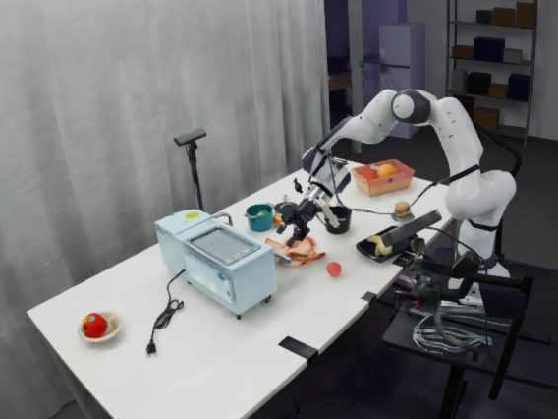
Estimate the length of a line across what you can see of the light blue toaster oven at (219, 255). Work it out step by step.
True size ≈ 24.5 cm
Opposite edges: (197, 287), (238, 230)
Apparent size = √((238 − 197)² + (287 − 230)²) = 70 px
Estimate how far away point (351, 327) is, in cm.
245.6
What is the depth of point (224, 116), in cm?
212.9
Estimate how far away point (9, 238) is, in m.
1.595
